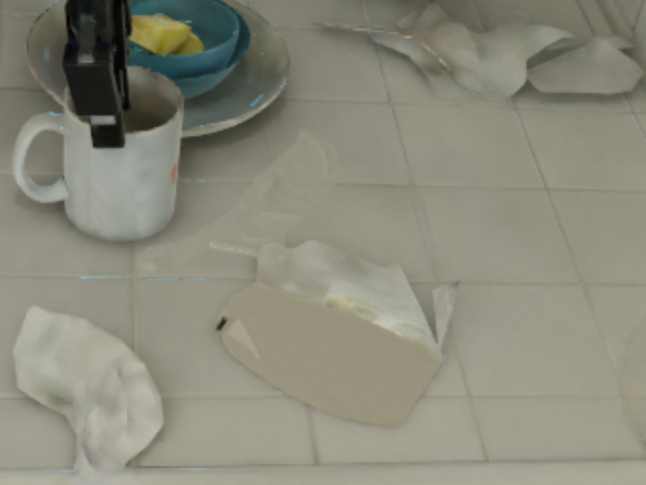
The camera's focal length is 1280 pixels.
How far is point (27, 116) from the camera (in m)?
1.032
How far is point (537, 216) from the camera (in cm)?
102.2
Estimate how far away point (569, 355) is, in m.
0.910
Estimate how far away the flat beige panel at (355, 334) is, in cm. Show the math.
Real size ≈ 15.2 cm
Edge pixels: (235, 295), (441, 362)
Size in the image = √((441 − 235)² + (362 − 295)²) = 217 px
Distance from the camera = focal length × real size ÷ size in the image = 1280 × 15.2 ÷ 217 = 89.7 cm
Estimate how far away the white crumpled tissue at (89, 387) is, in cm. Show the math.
Real size ≈ 11.3 cm
Edge pixels: (34, 307), (135, 454)
Size in the image = √((135 − 34)² + (454 − 307)²) = 178 px
Distance from the camera = focal length × real size ÷ size in the image = 1280 × 11.3 ÷ 178 = 81.3 cm
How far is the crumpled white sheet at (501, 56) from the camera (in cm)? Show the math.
Real size ≈ 24.8 cm
Edge pixels: (373, 41), (641, 74)
Size in the image = √((641 − 373)² + (74 − 41)²) = 270 px
Distance from the camera = focal length × real size ÷ size in the image = 1280 × 24.8 ÷ 270 = 117.6 cm
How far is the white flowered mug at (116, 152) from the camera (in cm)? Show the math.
Real size ≈ 11.3 cm
Edge pixels: (15, 142), (177, 158)
Size in the image = √((177 − 15)² + (158 − 142)²) = 163 px
Distance from the camera = focal length × real size ÷ size in the image = 1280 × 11.3 ÷ 163 = 88.7 cm
